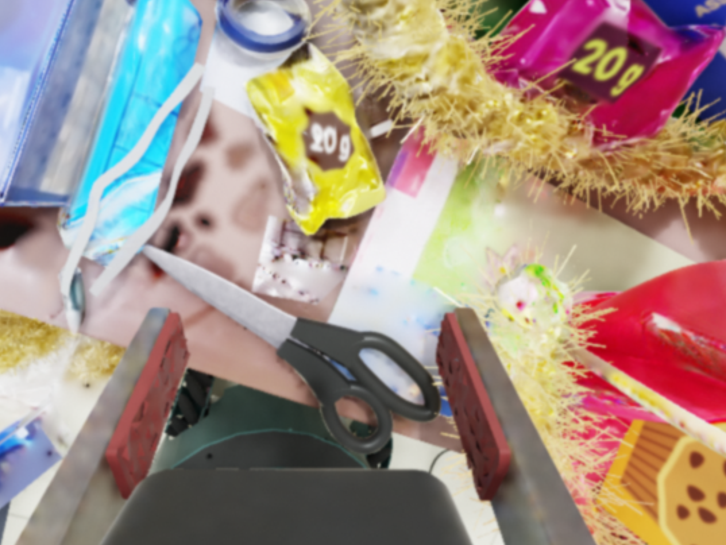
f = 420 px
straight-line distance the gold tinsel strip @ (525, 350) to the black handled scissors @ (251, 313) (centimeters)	12.9
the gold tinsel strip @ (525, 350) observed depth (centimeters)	18.1
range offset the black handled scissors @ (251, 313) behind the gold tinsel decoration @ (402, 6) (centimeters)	6.3
